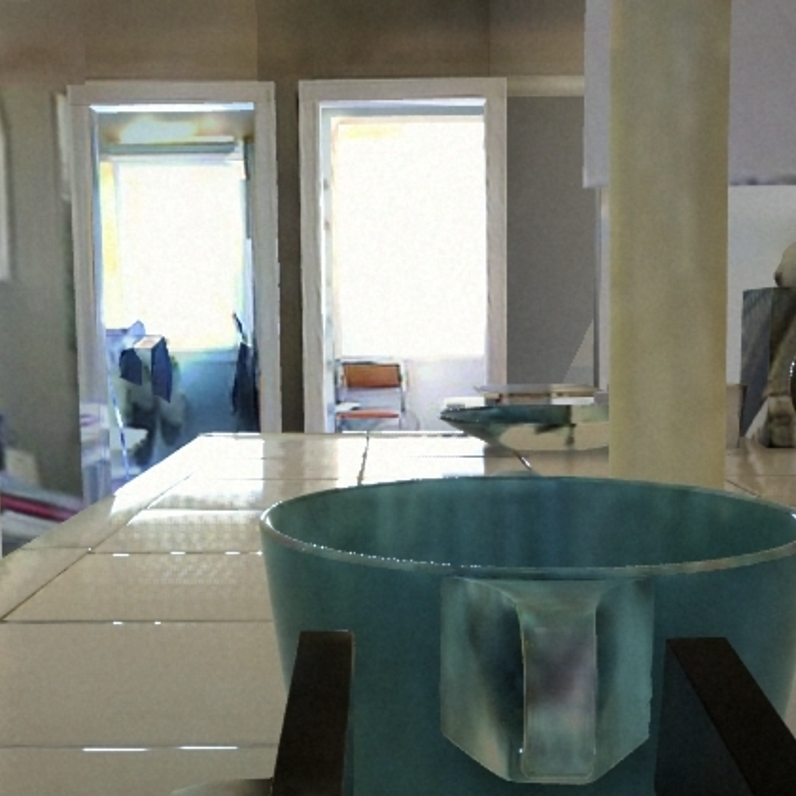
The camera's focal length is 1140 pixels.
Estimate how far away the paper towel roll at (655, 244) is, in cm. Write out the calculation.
Real size: about 5.7 cm
Edge pixels: (608, 244), (727, 244)
Apparent size = 727 - 608 = 119 px
Depth = focal length * real size / apparent size = 1140 * 5.7 / 119 = 54.6 cm
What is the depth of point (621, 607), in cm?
15.7
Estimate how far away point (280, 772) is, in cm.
10.7
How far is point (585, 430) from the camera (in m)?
0.830
